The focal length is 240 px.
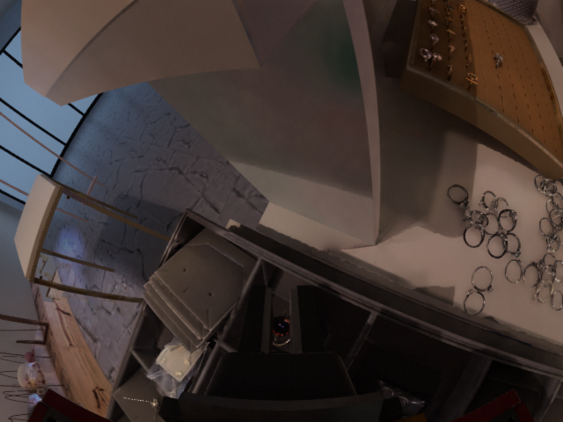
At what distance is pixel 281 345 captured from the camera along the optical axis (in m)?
0.135

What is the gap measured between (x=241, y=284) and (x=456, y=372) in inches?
5.89

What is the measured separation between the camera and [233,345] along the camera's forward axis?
13.3 centimetres

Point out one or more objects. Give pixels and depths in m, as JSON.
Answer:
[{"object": "solitaire ring", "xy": [281, 323], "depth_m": 0.110}]

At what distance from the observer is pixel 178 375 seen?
12.8 cm

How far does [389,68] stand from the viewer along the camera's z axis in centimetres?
23.4

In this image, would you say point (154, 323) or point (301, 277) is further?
point (154, 323)

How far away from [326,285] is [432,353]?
81 mm

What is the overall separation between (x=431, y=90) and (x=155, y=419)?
0.348m

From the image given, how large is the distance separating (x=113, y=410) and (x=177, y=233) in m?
0.200

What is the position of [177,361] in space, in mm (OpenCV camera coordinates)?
(-72, 104, 135)

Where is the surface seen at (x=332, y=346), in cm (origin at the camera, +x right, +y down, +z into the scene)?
(3.1, 8.3, 13.0)

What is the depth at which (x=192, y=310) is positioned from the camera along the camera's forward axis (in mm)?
136

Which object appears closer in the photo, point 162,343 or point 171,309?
point 171,309

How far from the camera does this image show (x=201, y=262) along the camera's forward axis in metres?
0.164

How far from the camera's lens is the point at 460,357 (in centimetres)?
9.8

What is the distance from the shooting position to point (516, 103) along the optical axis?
0.136m
